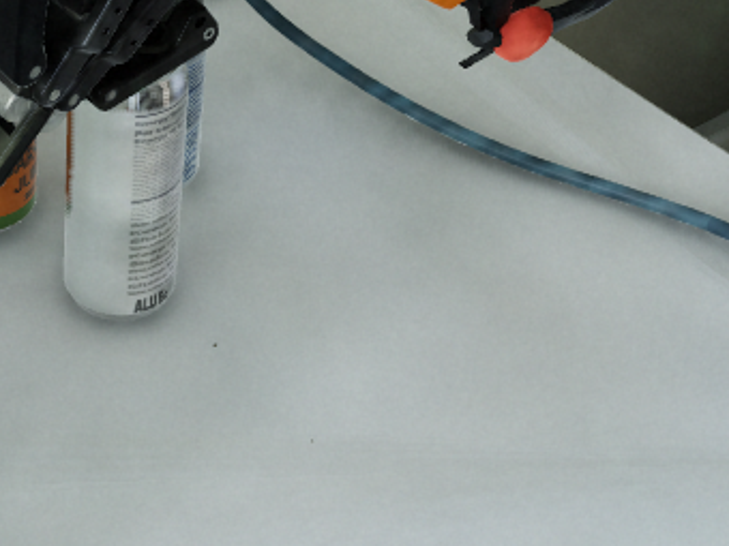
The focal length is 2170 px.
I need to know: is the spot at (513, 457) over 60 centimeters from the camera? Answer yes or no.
Yes.

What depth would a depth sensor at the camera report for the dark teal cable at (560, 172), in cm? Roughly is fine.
124

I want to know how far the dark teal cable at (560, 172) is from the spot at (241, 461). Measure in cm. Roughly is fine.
30

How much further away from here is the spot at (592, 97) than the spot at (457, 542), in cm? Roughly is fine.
29

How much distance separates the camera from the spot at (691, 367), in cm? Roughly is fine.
114

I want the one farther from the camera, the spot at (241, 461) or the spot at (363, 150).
spot at (363, 150)

